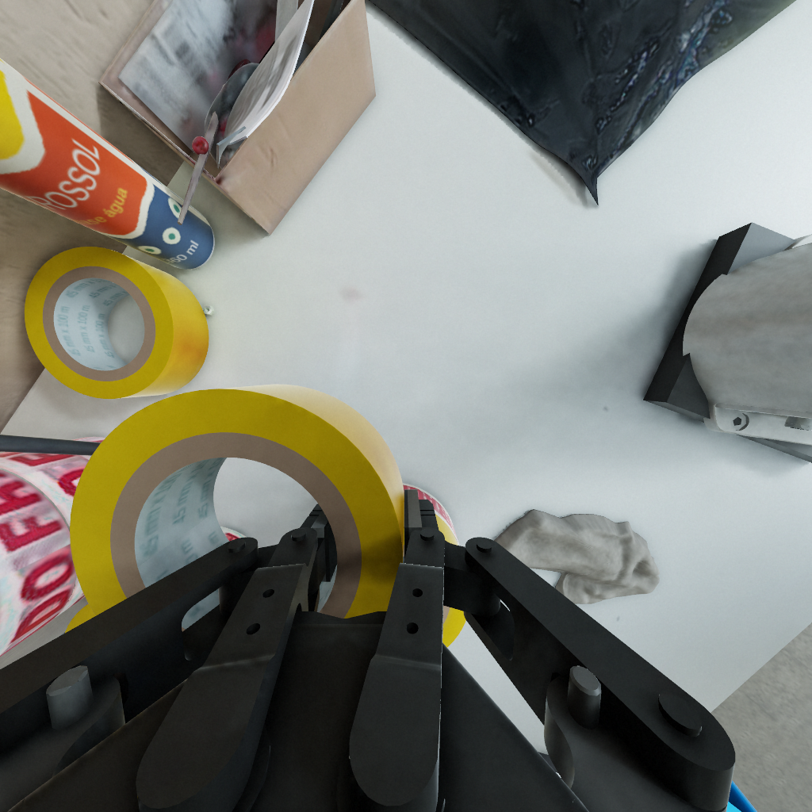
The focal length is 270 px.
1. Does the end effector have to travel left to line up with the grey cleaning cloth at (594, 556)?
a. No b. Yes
a
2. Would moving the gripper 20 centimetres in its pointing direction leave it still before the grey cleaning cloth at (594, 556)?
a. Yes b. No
b
